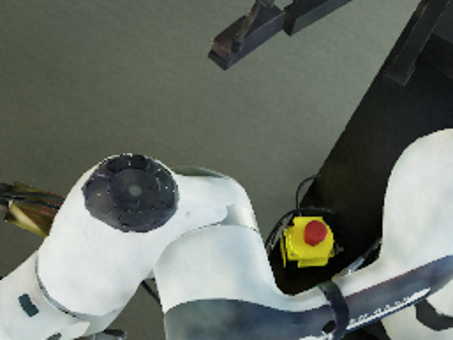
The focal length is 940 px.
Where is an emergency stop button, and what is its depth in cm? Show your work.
Position in the image: (302, 245)
Endpoints: (280, 244), (332, 240)
Apparent size = √((332 - 280)² + (244 - 240)²) = 52 px
Physical size ≈ 9.0 cm
Depth = focal length × physical size / apparent size = 940 × 9.0 / 52 = 162.7 cm
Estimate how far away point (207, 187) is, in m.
0.77
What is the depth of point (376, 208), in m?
1.72
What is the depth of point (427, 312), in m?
1.45
